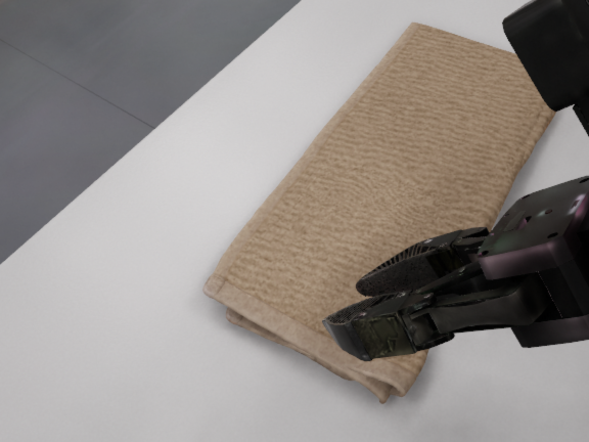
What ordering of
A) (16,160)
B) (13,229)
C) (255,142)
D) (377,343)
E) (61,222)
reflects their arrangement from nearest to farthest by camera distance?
(377,343), (61,222), (255,142), (13,229), (16,160)

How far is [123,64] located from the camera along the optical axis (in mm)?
1955

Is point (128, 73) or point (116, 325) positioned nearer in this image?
point (116, 325)

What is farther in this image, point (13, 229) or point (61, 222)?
point (13, 229)

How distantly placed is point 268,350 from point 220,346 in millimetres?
37

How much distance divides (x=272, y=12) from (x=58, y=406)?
172.2cm

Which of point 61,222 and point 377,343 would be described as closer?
point 377,343

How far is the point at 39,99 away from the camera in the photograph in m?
1.885

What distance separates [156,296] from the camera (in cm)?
57.0

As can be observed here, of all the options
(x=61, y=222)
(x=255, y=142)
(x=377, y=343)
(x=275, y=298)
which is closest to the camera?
(x=377, y=343)

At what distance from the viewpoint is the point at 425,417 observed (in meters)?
0.506

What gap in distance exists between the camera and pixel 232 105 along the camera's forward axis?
0.700 metres

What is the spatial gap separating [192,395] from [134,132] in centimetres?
136.5

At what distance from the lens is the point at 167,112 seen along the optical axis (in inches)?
72.23

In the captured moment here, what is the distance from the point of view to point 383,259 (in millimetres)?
565

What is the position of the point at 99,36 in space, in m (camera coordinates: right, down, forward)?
(-0.564, -0.534, 2.036)

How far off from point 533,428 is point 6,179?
1515mm

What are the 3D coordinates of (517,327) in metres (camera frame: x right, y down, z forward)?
(0.111, 0.053, 0.358)

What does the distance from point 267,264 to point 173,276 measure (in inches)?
3.18

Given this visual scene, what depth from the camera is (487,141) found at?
2.100 ft

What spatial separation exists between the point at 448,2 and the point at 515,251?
20.56 inches

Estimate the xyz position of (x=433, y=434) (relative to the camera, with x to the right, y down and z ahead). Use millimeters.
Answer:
(96, 149, 499)

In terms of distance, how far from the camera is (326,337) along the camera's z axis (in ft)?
1.727
